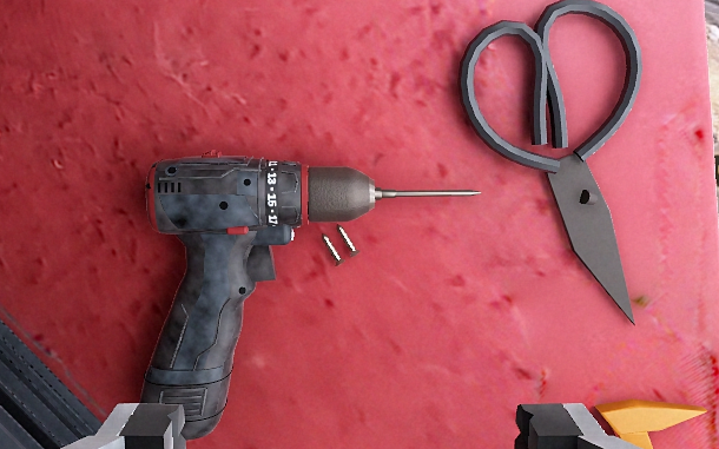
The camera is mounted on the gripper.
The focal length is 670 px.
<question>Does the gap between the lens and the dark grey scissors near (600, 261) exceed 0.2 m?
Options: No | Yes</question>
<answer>Yes</answer>
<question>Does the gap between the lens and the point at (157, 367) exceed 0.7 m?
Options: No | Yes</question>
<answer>No</answer>
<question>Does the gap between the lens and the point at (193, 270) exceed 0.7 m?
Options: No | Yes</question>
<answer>No</answer>
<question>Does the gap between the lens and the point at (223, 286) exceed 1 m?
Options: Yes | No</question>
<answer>No</answer>
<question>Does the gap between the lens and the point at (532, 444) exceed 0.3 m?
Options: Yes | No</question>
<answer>No</answer>
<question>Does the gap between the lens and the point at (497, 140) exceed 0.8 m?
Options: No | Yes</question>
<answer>No</answer>
